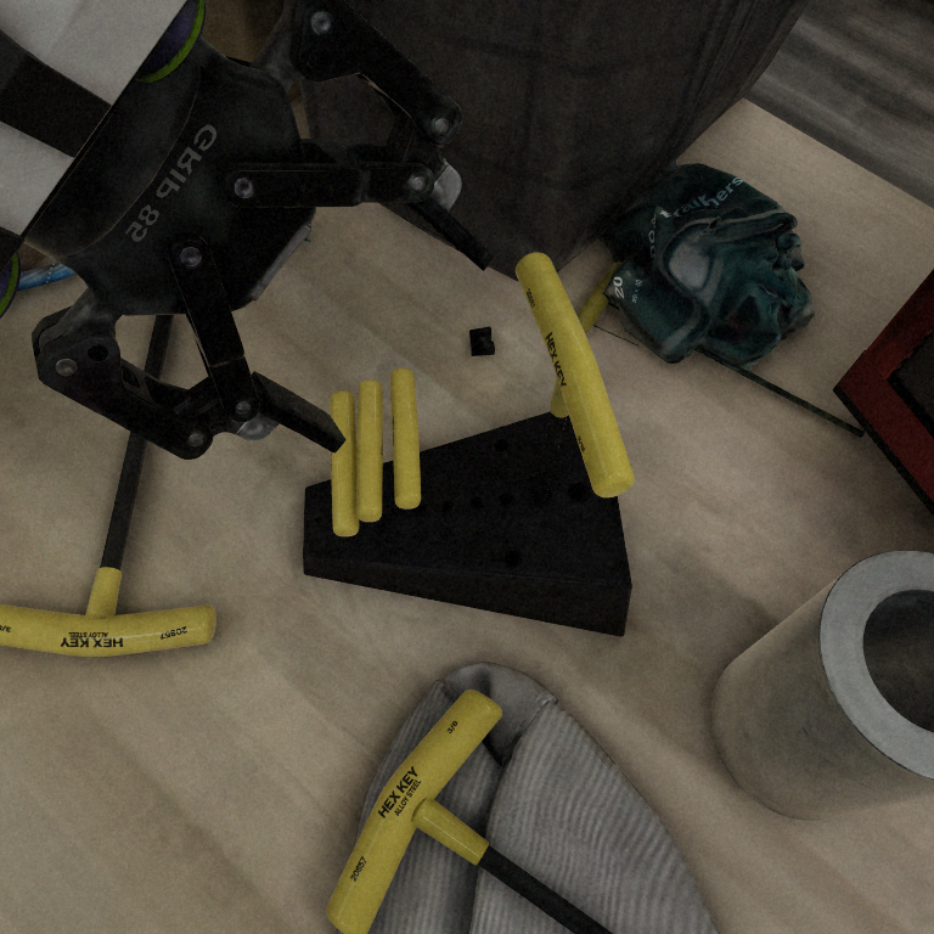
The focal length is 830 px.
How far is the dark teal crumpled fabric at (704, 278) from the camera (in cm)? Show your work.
True span ≈ 13.7 cm
Edges: (642, 343), (777, 203)
Span in the image = sqrt((777 - 642)^2 + (343 - 203)^2) = 194 px
Distance from the camera = focal length * true span / span in the image = 830 * 13.7 / 194 = 58.6 cm
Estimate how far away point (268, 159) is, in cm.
24.3
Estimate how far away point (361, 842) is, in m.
0.409
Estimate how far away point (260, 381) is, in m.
0.297
